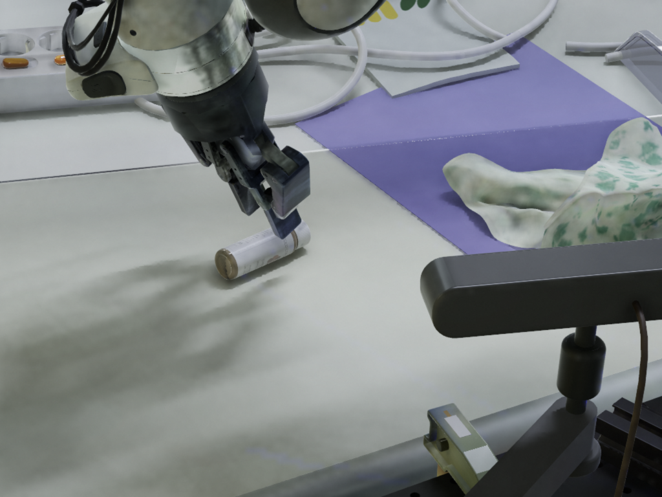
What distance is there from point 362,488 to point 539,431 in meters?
0.33

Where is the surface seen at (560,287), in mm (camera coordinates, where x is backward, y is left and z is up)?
(-1287, -118, -20)

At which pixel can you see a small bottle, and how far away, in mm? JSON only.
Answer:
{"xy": [255, 254], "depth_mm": 1835}

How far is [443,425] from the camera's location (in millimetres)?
1564

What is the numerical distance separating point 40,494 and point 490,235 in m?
0.46

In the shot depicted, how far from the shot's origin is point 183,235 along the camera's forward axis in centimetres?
188.5

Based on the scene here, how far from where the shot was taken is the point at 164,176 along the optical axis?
1955 millimetres

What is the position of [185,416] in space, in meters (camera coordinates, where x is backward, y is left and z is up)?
(-1.695, 0.098, -0.114)

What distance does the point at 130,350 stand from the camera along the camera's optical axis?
175.6 centimetres

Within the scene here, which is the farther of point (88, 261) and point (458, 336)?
point (88, 261)

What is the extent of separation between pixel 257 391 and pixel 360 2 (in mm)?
303

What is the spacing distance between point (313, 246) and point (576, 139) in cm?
27.7

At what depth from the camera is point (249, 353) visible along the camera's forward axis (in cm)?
176.2

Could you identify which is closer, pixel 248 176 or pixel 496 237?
pixel 248 176

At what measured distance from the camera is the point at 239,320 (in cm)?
179.5

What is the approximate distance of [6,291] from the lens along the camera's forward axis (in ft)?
5.94

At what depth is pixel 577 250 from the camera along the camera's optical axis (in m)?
1.31

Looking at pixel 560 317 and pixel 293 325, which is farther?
pixel 293 325
